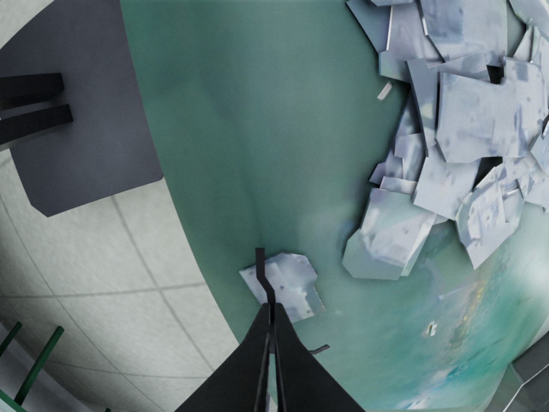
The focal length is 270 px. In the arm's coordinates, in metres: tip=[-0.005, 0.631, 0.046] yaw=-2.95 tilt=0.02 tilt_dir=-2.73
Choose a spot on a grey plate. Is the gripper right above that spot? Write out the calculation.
Grey plate: at (485, 128)
Where the gripper would land: (271, 282)
Offset right in the image ≈ 0.094 m
Offset up in the image ≈ 0.087 m
Image right, in the arm's axes = (cos(yaw), sin(yaw)) = (cos(-2.95), sin(-2.95)) = (-0.982, -0.190)
Image up, in the arm's axes = (-sin(yaw), cos(yaw)) = (0.190, -0.982)
Move = offset right * image right + offset up * image up = 0.094 * (-0.982, -0.190) + 0.087 * (0.190, -0.982) = (-0.076, -0.103) m
New position = tip + move = (-0.005, 0.631) + (-0.076, -0.103) = (-0.081, 0.528) m
Length of the move = sqrt((-0.076)^2 + (-0.103)^2) = 0.128 m
Lined up (within 0.02 m)? 0.128 >= 0.02, so no
